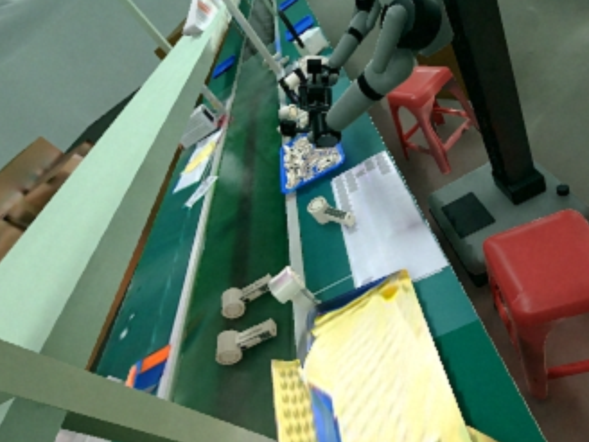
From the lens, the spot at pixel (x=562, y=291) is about 75.4 cm away.
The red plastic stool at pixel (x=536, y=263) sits 82.8 cm from the camera.
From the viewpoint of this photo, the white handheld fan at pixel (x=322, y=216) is 99.5 cm away.
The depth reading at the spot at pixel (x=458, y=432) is 47.5 cm.
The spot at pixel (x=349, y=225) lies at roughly 92.0 cm from the camera.
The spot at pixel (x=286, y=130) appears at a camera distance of 92.2 cm.
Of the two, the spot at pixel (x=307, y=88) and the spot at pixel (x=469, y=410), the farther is the spot at pixel (x=307, y=88).
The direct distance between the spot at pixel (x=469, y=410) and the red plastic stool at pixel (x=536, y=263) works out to 50.3 cm.
